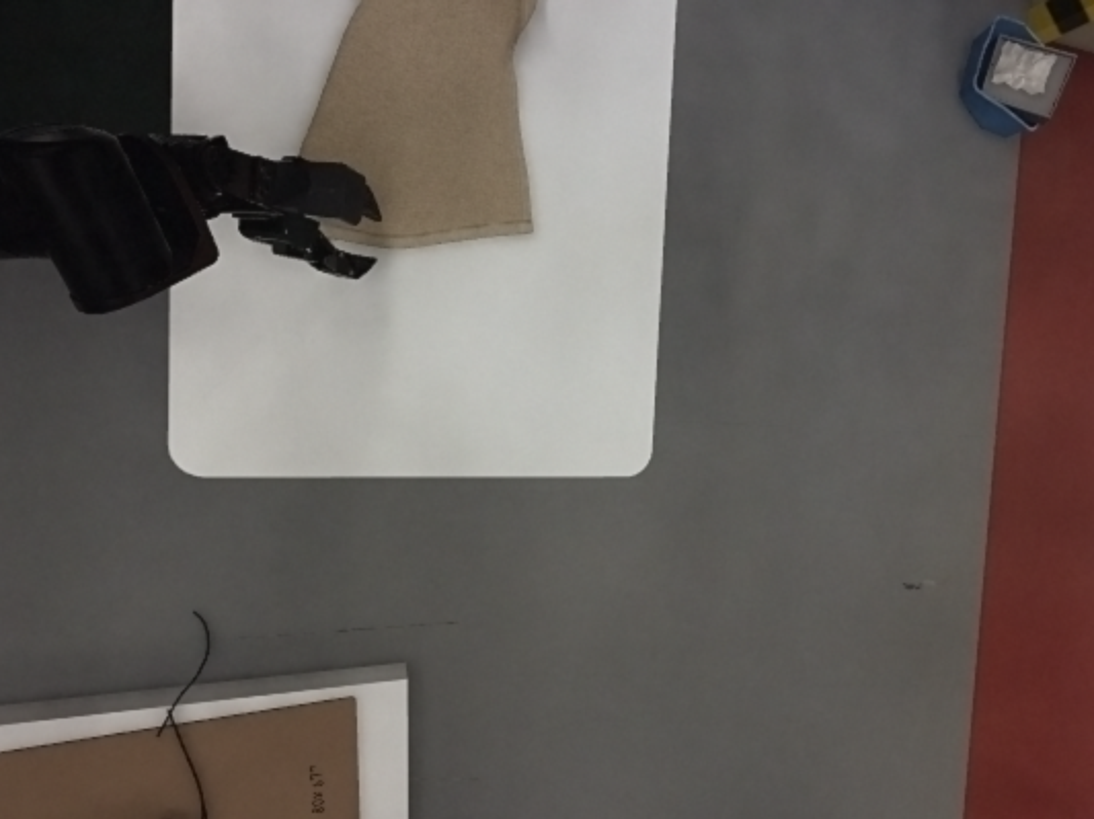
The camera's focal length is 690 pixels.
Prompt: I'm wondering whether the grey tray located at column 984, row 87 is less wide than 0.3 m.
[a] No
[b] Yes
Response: b

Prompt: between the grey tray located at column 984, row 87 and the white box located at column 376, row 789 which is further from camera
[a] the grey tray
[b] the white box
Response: a

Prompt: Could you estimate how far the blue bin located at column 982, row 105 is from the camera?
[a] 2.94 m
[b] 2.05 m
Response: b

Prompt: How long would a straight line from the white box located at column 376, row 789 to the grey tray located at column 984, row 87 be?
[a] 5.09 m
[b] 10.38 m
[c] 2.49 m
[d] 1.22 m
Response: c

